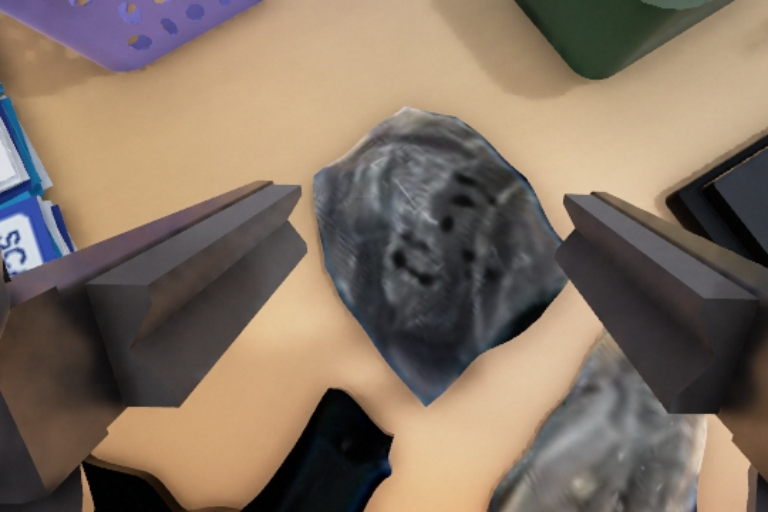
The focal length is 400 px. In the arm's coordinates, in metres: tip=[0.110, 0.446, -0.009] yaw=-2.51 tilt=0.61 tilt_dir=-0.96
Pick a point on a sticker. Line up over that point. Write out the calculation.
Sticker: at (10, 142)
Spot straight below the gripper: (431, 240)
Offset right in the image ≈ -0.167 m
Offset up in the image ≈ 0.037 m
Image right, in the arm's axes = (cos(yaw), sin(yaw)) = (cos(-2.51), sin(-2.51)) = (-0.807, -0.590)
Image up, in the arm's axes = (-sin(yaw), cos(yaw)) = (0.590, -0.807)
Move = offset right × image right + offset up × image up = -0.167 × (-0.807, -0.590) + 0.037 × (0.590, -0.807) = (0.157, 0.069) m
Goal = tip + move = (0.110, 0.446) + (0.157, 0.069) = (0.267, 0.515) m
Length of the move = √(0.157² + 0.069²) = 0.171 m
Lined up before the move (within 0.02 m)? 0.171 ≥ 0.02, so no
